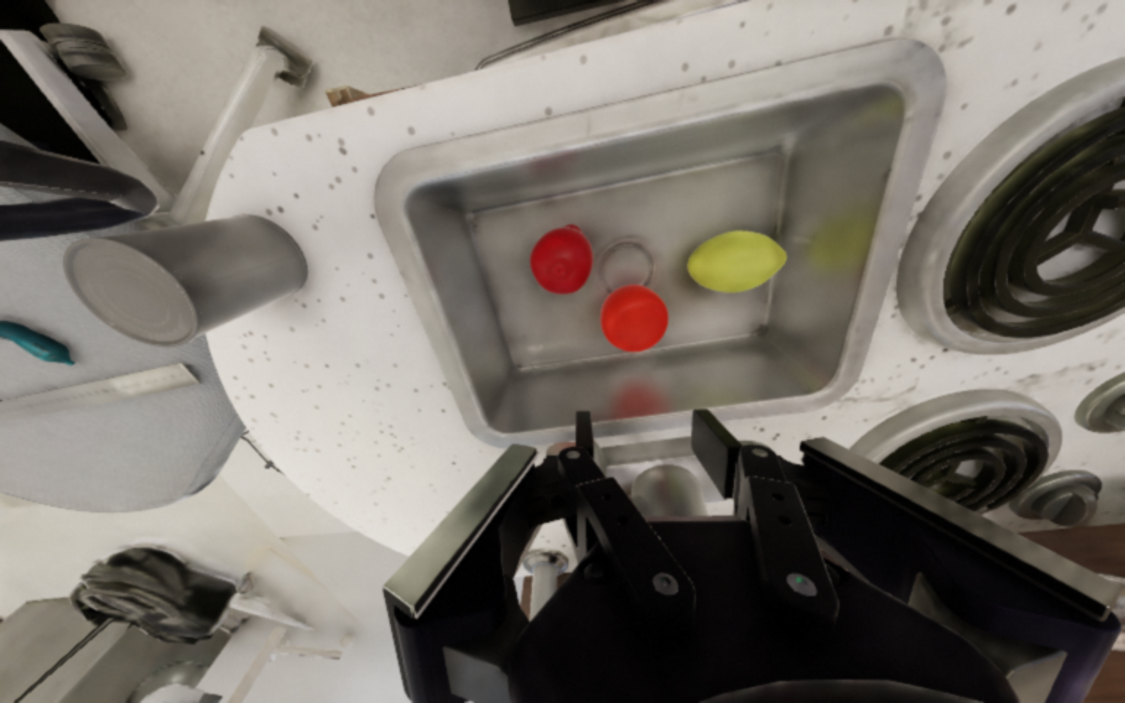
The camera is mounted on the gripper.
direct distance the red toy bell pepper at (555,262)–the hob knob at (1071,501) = 41.9cm
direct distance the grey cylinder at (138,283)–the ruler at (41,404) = 46.0cm
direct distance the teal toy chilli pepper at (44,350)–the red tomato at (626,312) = 51.8cm
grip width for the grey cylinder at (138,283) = 4.6cm
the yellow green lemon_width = 3.8cm
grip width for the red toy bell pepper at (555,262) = 4.0cm
